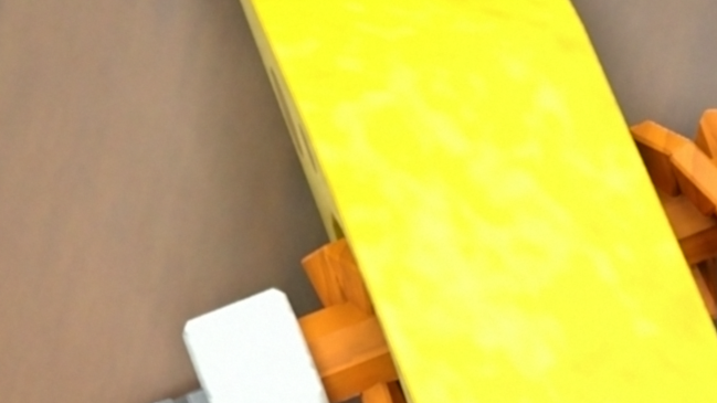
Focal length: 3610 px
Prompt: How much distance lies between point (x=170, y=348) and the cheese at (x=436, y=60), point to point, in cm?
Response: 5.1cm

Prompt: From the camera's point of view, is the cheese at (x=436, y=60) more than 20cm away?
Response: yes

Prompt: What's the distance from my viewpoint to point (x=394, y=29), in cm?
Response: 39.6cm

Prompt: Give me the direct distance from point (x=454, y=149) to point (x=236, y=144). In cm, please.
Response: 4.4cm

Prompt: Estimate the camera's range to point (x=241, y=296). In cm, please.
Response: 41.9cm

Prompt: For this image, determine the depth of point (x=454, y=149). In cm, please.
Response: 38.6cm

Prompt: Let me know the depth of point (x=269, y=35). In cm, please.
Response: 40.0cm

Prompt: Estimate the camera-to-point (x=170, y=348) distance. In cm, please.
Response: 41.7cm

